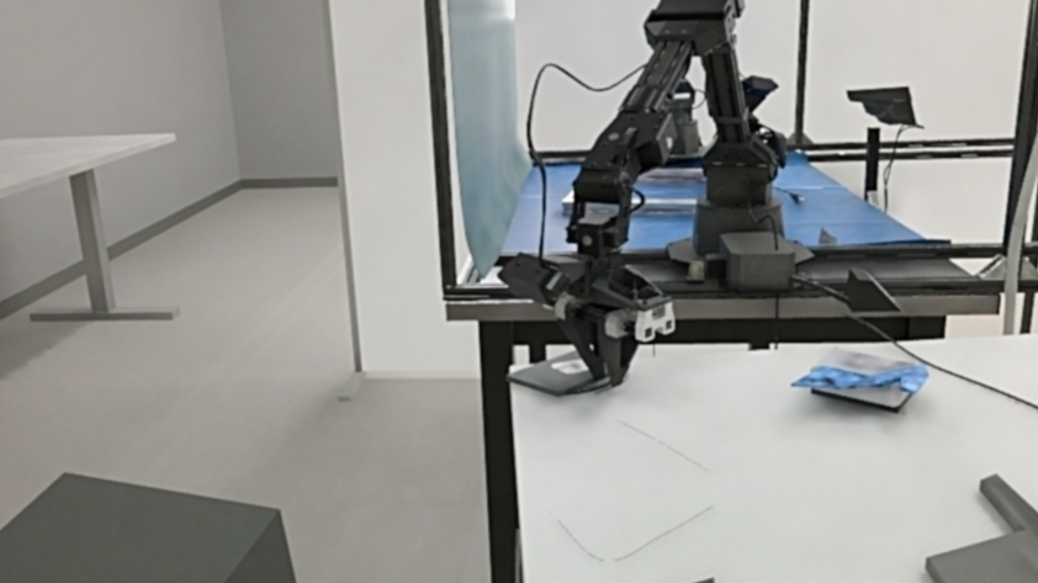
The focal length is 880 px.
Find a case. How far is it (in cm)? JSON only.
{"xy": [854, 377], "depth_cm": 88.1}
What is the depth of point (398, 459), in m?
2.325
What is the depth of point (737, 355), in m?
1.044
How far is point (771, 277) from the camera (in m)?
1.143
